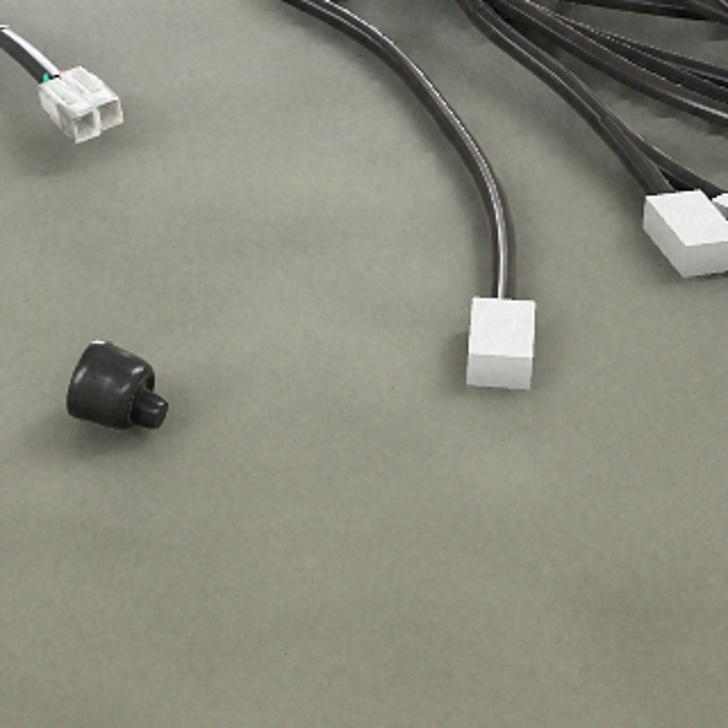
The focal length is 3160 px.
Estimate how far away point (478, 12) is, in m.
0.888
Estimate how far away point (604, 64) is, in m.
0.859
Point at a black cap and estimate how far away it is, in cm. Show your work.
Pixel: (119, 394)
Edge pixels: (73, 373), (167, 402)
Span in the image = sqrt((167 - 73)**2 + (402 - 373)**2) = 98 px
True span ~ 2.3 cm
Distance from the camera = focal length * true span / span in the image = 3160 * 2.3 / 98 = 74.2 cm
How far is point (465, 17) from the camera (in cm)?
89.4
